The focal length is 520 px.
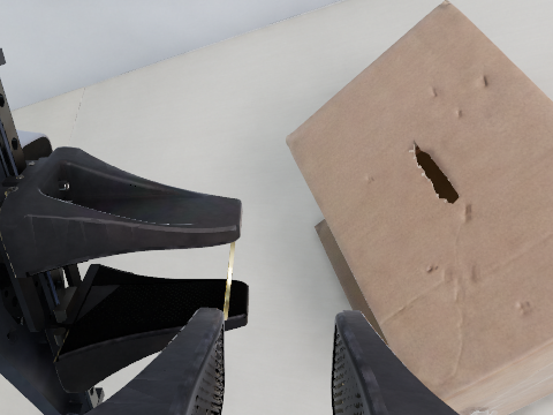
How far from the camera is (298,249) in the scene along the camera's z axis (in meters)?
0.457

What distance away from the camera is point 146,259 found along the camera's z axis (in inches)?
23.03

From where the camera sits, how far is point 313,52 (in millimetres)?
521

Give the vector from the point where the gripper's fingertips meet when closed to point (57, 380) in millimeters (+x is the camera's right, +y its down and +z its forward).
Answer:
(-95, 42, 95)

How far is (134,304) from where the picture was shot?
0.206 m

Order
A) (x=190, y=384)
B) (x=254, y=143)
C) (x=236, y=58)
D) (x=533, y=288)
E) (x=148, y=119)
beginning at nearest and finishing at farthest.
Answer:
(x=190, y=384), (x=533, y=288), (x=254, y=143), (x=236, y=58), (x=148, y=119)

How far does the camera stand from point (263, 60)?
56.6 cm

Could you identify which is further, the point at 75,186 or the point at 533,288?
the point at 533,288

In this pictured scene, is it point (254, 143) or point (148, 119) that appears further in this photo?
point (148, 119)

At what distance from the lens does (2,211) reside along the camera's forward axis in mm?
157

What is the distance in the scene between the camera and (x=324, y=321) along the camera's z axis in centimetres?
41.9

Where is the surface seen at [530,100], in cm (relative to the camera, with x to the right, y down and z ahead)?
(12.7, -5.3, 26.2)

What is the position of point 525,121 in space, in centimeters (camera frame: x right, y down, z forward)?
(12.4, -4.3, 26.1)

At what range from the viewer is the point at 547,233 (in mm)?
239

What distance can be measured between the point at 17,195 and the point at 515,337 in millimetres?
211

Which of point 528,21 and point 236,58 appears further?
point 236,58

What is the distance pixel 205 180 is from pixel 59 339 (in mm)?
378

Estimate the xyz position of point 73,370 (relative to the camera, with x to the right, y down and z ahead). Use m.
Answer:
(-0.075, 0.060, 0.189)

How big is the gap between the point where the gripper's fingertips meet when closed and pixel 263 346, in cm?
33.5

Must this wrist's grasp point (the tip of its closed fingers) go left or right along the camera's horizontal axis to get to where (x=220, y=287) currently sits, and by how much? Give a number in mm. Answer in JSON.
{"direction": "left", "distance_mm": 23}

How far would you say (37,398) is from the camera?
210 mm

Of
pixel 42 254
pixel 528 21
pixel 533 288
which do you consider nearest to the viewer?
pixel 42 254

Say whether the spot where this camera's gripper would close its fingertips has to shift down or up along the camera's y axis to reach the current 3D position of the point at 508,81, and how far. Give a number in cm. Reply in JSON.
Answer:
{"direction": "up", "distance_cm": 9.8}

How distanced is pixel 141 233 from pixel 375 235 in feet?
0.521

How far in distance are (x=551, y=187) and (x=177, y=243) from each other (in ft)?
0.579

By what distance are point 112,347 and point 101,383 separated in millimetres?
423

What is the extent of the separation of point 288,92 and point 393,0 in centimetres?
12.9
